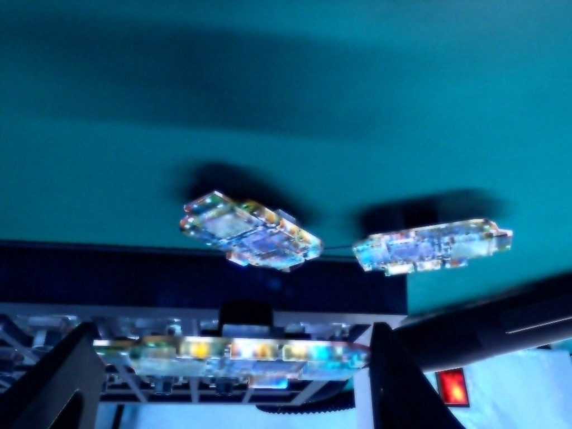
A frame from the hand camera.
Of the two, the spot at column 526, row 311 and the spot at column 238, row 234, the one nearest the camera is the spot at column 238, row 234.
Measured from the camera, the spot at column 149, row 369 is 120 mm away.
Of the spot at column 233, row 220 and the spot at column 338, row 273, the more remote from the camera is the spot at column 338, row 273.
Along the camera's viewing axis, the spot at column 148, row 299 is 238 mm out.
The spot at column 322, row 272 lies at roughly 256 mm from the camera.
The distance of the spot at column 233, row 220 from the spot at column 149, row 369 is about 75 mm.
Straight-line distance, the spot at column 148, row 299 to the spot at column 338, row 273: 97 mm.
